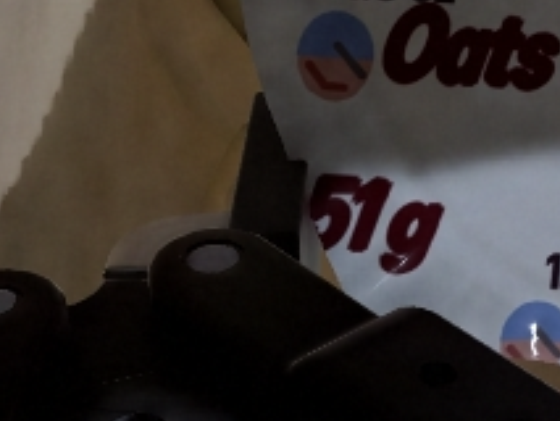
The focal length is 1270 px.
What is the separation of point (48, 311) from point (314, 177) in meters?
0.04

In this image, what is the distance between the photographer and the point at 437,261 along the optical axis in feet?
0.46

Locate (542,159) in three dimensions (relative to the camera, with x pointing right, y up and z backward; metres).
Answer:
(0.029, 0.006, -0.137)

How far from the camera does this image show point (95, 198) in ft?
0.93

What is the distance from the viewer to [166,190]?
1.107ft

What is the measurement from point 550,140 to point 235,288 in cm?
4.6

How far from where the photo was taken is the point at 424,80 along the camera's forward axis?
134 millimetres

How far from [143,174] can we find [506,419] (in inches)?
9.66

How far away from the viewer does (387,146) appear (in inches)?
5.34

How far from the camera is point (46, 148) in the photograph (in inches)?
9.70

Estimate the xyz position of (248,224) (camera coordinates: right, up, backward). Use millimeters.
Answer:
(-3, -1, -125)

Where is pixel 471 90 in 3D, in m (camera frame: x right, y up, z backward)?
(0.021, 0.013, -0.135)

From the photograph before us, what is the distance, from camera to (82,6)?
25.5 centimetres

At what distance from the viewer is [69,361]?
4.41 inches

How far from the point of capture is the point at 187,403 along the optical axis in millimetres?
114
